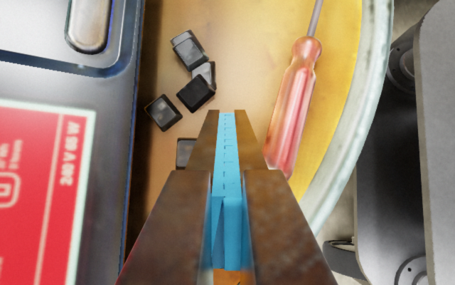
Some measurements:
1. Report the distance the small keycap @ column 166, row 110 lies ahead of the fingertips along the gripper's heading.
2.0 cm
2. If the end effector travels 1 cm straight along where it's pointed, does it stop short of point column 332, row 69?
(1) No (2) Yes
(2) Yes
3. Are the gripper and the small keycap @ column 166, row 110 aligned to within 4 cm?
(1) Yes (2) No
(1) Yes
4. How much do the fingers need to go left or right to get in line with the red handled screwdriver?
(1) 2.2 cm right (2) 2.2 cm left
(1) 2.2 cm right
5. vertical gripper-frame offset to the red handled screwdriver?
0.6 cm up
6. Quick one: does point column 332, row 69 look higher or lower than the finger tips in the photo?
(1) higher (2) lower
(1) higher
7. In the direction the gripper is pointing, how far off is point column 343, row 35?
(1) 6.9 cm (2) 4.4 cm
(2) 4.4 cm
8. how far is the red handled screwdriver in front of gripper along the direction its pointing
1.3 cm
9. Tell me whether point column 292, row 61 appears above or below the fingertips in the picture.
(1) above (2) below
(1) above
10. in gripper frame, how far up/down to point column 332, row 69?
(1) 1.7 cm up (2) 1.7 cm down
(1) 1.7 cm up
